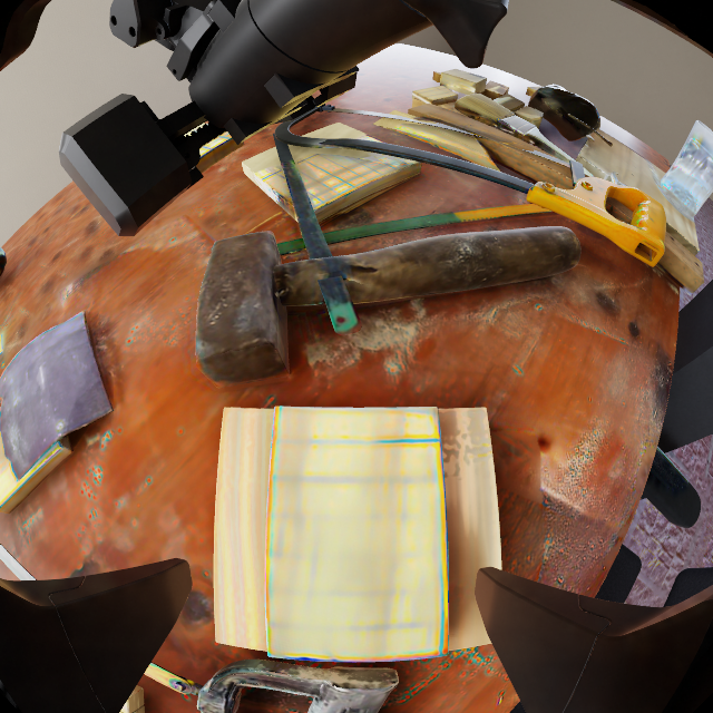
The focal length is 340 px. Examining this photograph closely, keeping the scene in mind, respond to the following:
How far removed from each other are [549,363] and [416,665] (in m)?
0.196

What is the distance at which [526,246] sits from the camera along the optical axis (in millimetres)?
190

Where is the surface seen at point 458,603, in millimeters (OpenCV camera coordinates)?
(46, 112, 119)

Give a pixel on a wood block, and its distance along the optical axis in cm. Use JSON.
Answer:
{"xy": [477, 86], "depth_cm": 35.7}

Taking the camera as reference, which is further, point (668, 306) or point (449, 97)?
point (449, 97)

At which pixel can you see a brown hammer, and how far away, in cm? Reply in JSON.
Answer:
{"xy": [230, 300], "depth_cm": 16.4}

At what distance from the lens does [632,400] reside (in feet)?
0.597

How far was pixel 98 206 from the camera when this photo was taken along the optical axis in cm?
10.8

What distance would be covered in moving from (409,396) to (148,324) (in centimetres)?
18.5

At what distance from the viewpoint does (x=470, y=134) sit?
0.966 ft

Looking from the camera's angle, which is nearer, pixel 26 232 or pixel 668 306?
pixel 668 306

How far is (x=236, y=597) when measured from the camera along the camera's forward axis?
0.393 ft

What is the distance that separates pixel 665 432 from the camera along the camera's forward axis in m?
0.369

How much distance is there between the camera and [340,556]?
0.386 feet

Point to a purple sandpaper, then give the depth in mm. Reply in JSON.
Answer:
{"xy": [49, 370], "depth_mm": 174}

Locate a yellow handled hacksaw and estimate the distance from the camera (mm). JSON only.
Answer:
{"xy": [593, 211], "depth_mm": 201}

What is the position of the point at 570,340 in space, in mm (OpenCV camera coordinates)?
(150, -11, 204)

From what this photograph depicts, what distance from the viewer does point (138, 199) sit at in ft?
0.352

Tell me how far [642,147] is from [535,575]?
0.779 m

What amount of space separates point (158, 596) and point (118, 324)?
215 mm

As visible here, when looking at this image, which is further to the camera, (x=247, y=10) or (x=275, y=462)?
(x=275, y=462)
